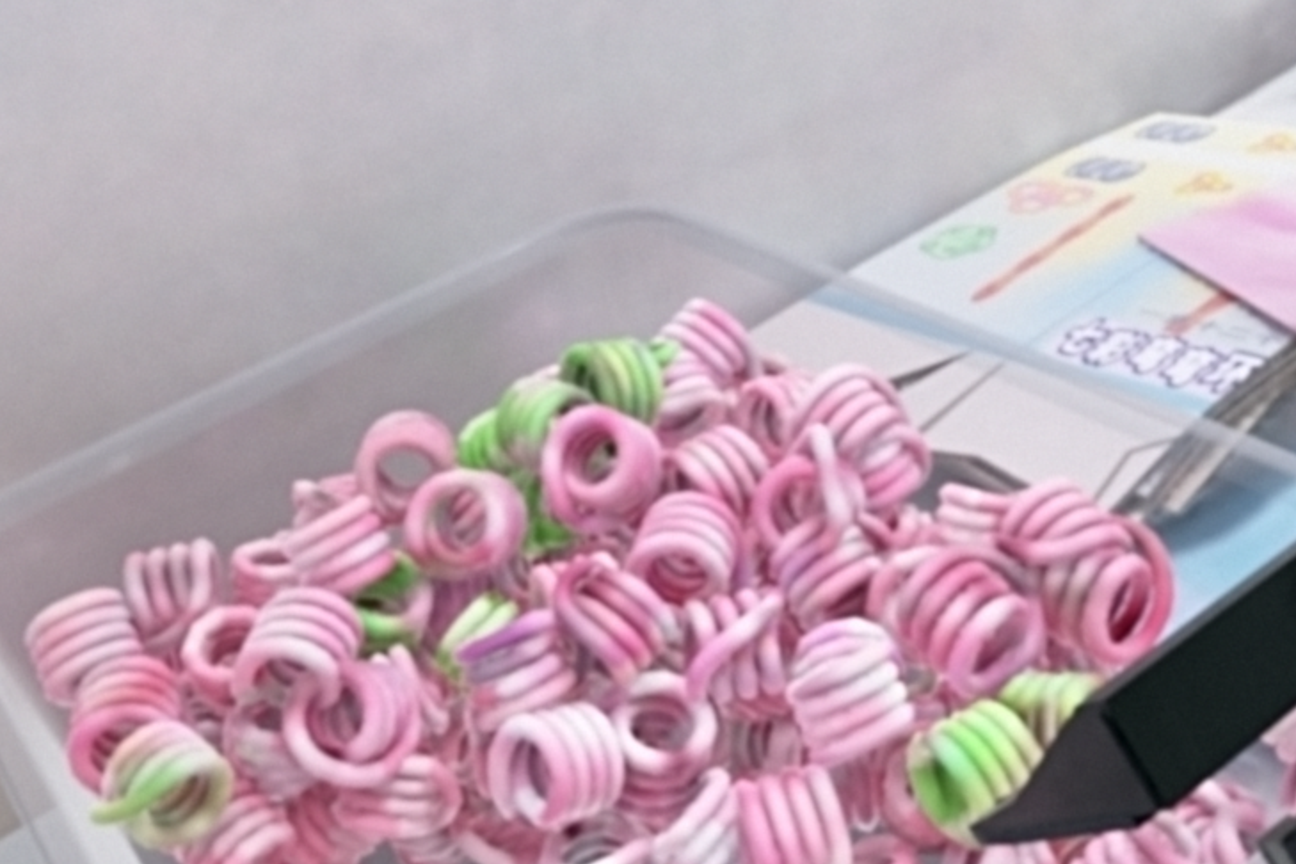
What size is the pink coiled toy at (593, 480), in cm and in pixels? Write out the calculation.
Real size ~ 4.3 cm
Edges: (570, 527), (625, 417)
Size in the image = sqrt((625 - 570)**2 + (527 - 417)**2) = 123 px
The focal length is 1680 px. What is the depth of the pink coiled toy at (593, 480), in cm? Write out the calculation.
Depth = focal length * real size / size in the image = 1680 * 4.3 / 123 = 58.7 cm
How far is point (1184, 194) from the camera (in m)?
0.854
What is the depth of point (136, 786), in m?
0.517
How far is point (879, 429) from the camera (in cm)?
59.6
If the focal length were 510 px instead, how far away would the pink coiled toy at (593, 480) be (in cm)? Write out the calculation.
Depth = focal length * real size / size in the image = 510 * 4.3 / 123 = 17.8 cm
